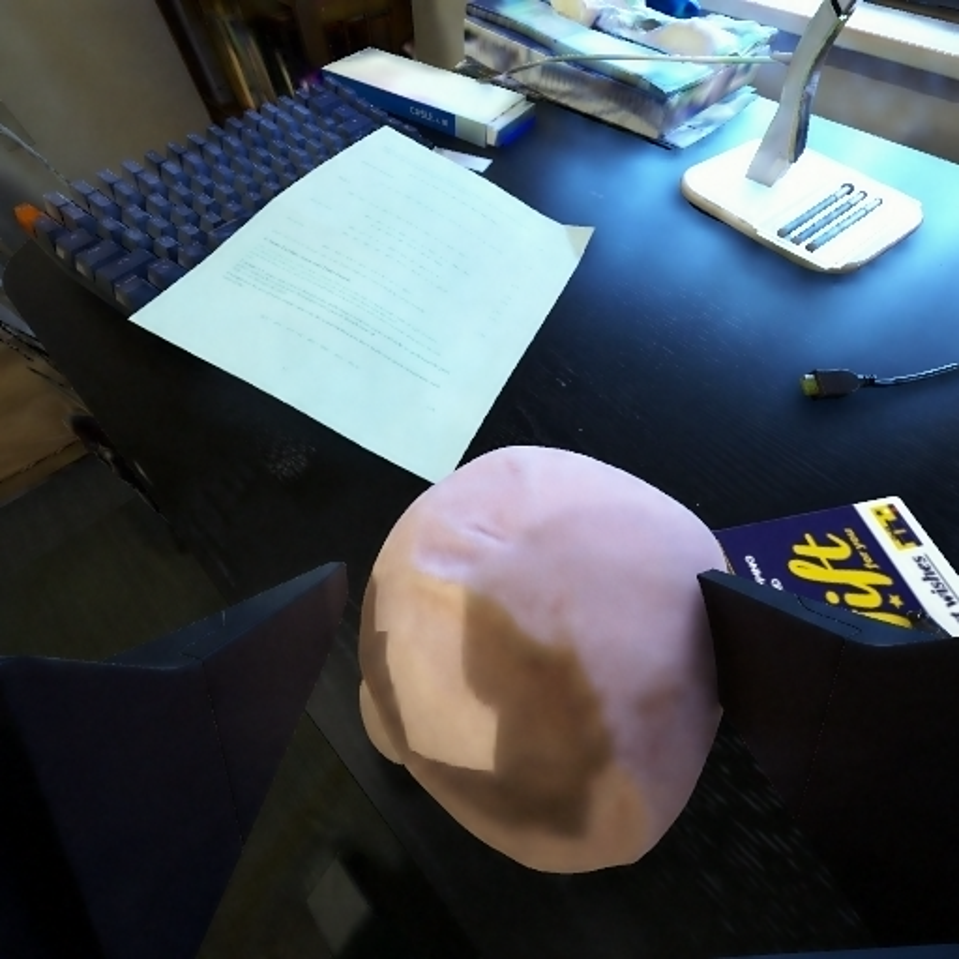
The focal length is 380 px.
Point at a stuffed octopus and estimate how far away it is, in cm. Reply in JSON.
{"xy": [592, 641], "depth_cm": 7.7}
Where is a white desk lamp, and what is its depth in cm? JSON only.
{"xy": [750, 171], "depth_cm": 37.4}
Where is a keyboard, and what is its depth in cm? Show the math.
Pixel: (216, 177)
Edge pixels: (60, 267), (402, 122)
Size in the image = sqrt((402 - 60)^2 + (267 - 122)^2) = 371 px
True size ≈ 30.6 cm
Distance from the camera = focal length * true size / size in the image = 380 * 30.6 / 371 = 31.3 cm
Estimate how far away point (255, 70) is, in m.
1.07
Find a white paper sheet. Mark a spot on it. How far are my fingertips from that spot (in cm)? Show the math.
Where the fingertips would meet: at (501, 578), depth ≈ 11.0 cm
White paper sheet: at (424, 285), depth ≈ 28.8 cm
Ahead = object depth - fingertip depth = 28.8 - 11.0 = 17.8 cm
Right of the fingertips ≈ -4.8 cm
Down from the fingertips ≈ -17.3 cm
Straight-line distance = sqrt(ahead^2 + right^2 + down^2) = sqrt(17.8^2 + (-4.8)^2 + (-17.3)^2) = 25.3 cm
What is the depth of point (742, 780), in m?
0.17
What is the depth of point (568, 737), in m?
0.07
